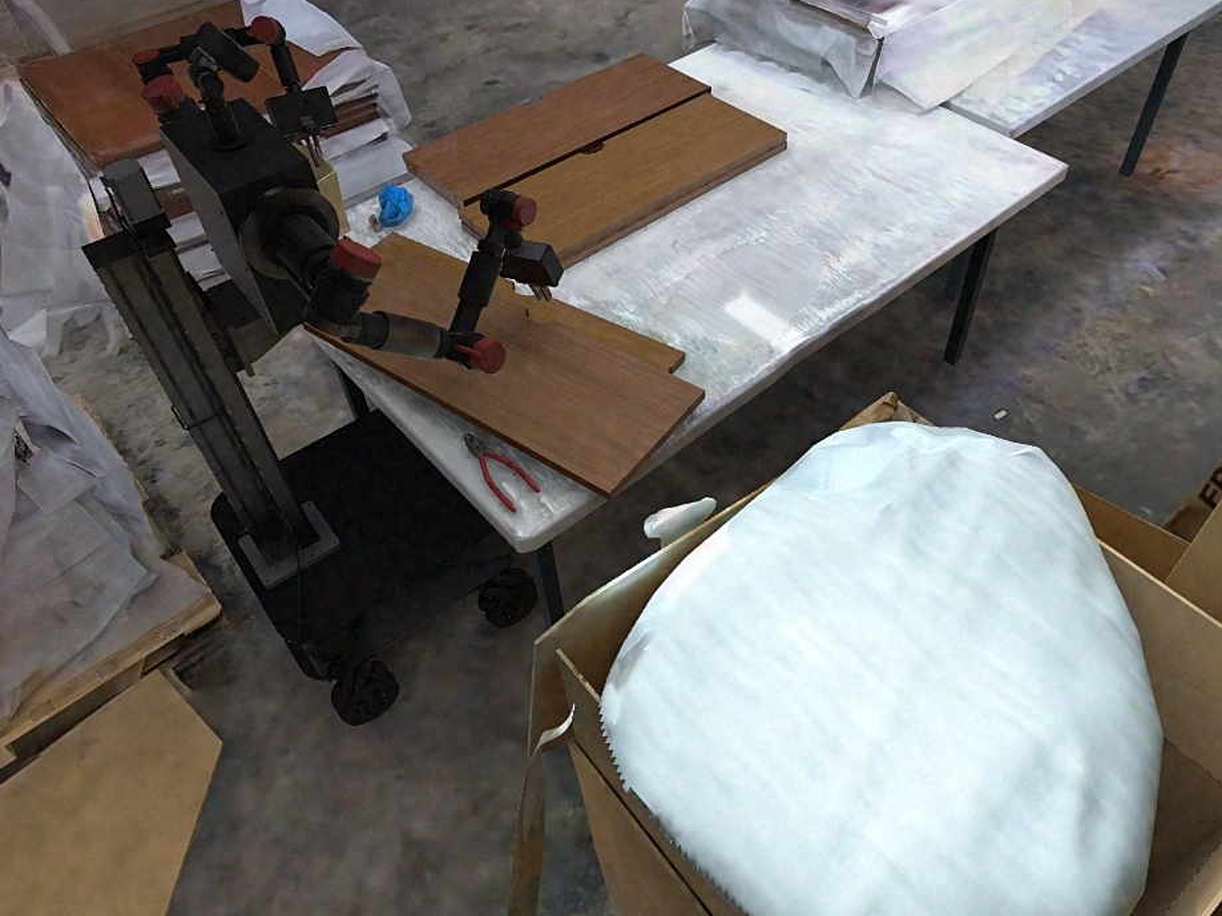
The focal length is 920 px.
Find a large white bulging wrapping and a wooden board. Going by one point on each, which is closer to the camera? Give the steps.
Large white bulging wrapping: pixel (894, 578), depth ~ 117.4 cm
Wooden board: pixel (603, 243), depth ~ 224.6 cm
Compare the depths: 117.4 < 224.6
Closer: large white bulging wrapping
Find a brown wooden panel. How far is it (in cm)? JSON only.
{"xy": [680, 165], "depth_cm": 241.5}
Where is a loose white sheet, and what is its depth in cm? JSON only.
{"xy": [301, 28], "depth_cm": 330.2}
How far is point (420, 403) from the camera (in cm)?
191.8
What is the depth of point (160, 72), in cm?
205.7
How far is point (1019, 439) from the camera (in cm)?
272.0
